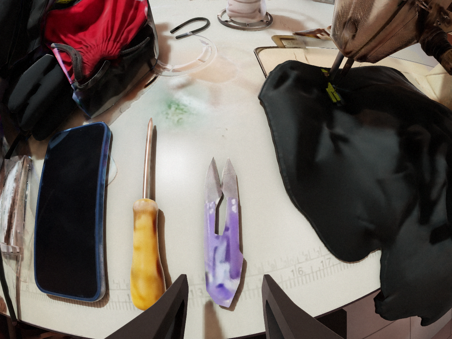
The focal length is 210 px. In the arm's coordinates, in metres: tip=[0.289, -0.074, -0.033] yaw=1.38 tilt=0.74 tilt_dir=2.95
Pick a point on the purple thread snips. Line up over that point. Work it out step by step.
Purple thread snips: pixel (226, 260)
Spot straight below the gripper: (225, 278)
Offset right in the image ≈ 0.001 m
Offset up in the image ≈ 0.012 m
Image right, in the arm's axes = (cos(yaw), sin(yaw)) = (cos(1.38), sin(1.38)) = (0.190, 0.982)
Image up, in the arm's axes = (-sin(yaw), cos(yaw)) = (-0.982, 0.190)
Move = offset right × image right + offset up × image up = 0.001 × (0.190, 0.982) + 0.012 × (-0.982, 0.190) = (-0.012, 0.003) m
Goal = tip + move = (0.289, -0.074) + (-0.012, 0.003) = (0.277, -0.071) m
Length of the move = √((-0.012)² + 0.003²) = 0.012 m
Lined up already (within 0.02 m)? 0.012 < 0.02, so yes
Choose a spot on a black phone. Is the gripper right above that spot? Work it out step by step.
Black phone: pixel (78, 270)
Spot straight below the gripper: (225, 278)
Offset right in the image ≈ -0.118 m
Offset up in the image ≈ -0.008 m (measured in the arm's xy plane; from this camera angle, the point appears above the landing spot)
Image right, in the arm's axes = (cos(yaw), sin(yaw)) = (cos(1.38), sin(1.38)) = (0.190, 0.982)
Image up, in the arm's axes = (-sin(yaw), cos(yaw)) = (-0.982, 0.190)
Move = offset right × image right + offset up × image up = -0.118 × (0.190, 0.982) + (-0.008) × (-0.982, 0.190) = (-0.015, -0.117) m
Goal = tip + move = (0.289, -0.074) + (-0.015, -0.117) = (0.274, -0.191) m
Length of the move = √((-0.015)² + (-0.117)²) = 0.118 m
Lined up (within 0.02 m)? 0.118 ≥ 0.02, so no
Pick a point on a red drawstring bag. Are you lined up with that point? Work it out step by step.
Red drawstring bag: pixel (100, 41)
Spot straight below the gripper: (225, 278)
Offset right in the image ≈ -0.126 m
Offset up in the image ≈ 0.198 m
Image right, in the arm's axes = (cos(yaw), sin(yaw)) = (cos(1.38), sin(1.38)) = (0.190, 0.982)
Image up, in the arm's axes = (-sin(yaw), cos(yaw)) = (-0.982, 0.190)
Move = offset right × image right + offset up × image up = -0.126 × (0.190, 0.982) + 0.198 × (-0.982, 0.190) = (-0.218, -0.086) m
Goal = tip + move = (0.289, -0.074) + (-0.218, -0.086) = (0.071, -0.160) m
Length of the move = √((-0.218)² + (-0.086)²) = 0.234 m
Lined up (within 0.02 m)? 0.234 ≥ 0.02, so no
